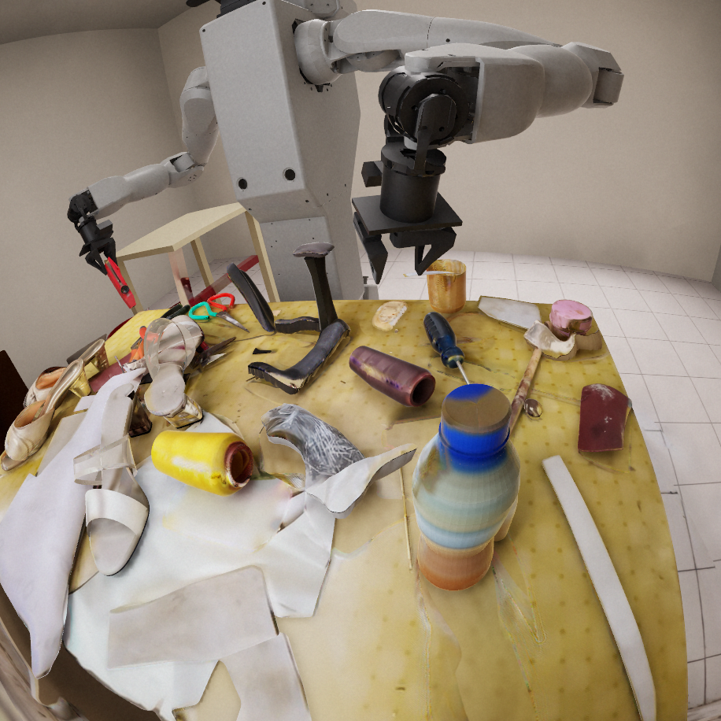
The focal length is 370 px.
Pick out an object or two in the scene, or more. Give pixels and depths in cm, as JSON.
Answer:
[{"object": "yellow thread cone", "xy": [198, 455], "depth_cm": 33.9}, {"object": "water bottle", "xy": [470, 512], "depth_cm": 17.4}, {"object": "amber cup", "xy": [445, 291], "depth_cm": 57.2}, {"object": "white lining sheet", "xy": [42, 572], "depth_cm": 25.2}, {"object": "blue black screwdriver", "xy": [441, 338], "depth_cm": 50.2}]

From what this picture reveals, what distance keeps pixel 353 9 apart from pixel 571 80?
27.55 inches

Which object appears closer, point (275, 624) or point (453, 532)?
point (453, 532)

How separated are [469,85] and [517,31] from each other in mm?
372

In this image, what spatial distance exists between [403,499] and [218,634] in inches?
8.62

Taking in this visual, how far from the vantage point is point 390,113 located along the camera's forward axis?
10.04 inches

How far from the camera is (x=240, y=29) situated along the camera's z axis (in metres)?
0.472

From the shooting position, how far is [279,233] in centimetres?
81.3

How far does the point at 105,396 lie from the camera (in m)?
0.509

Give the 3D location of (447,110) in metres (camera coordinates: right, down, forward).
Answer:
(0.068, -0.201, 0.240)

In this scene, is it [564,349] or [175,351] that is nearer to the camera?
[564,349]

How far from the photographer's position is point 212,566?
298mm

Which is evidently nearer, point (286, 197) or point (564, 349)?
point (564, 349)

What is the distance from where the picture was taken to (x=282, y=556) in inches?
11.93

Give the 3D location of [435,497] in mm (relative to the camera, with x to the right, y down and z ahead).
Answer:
(39, 71, 180)

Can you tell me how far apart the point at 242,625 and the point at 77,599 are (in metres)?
0.218

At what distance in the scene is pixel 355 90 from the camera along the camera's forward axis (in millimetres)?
797

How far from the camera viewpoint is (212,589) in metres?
0.276
